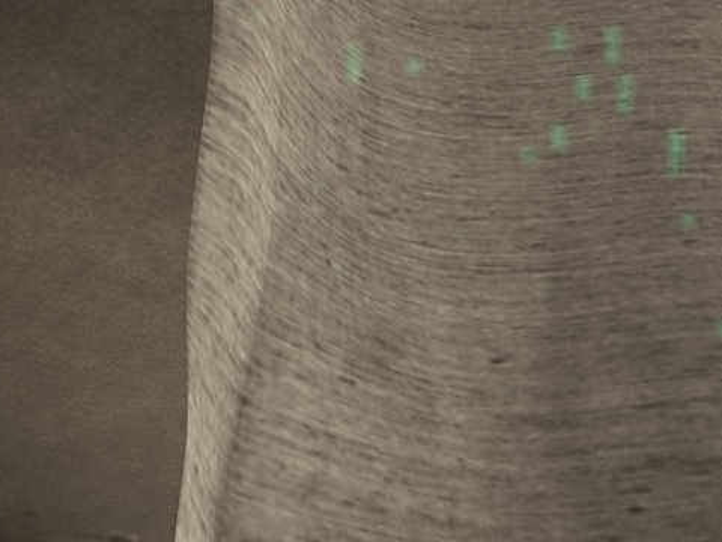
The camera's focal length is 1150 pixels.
**Compute the depth difference, the spot at pixel 712,127 minus the spot at pixel 655,453. [cm] Number only.**
6.8

**how far is it the spot at pixel 280,444 to the spot at pixel 676,184
[cm] Number only.**
16.6

**How far is the spot at pixel 712,127 away from the spot at pixel 322,250? [cm] Number only.**
14.8

**Depth of the spot at pixel 324,393 from the viewer? [cm] Number only.**
29.4

**Would the spot at pixel 322,250 be farther from the viewpoint than the spot at pixel 676,184? Write 1 for yes and 0 for no.**
0

**Could you estimate how far the spot at pixel 402,101 is from the camera? [cm] Number only.**
38.5

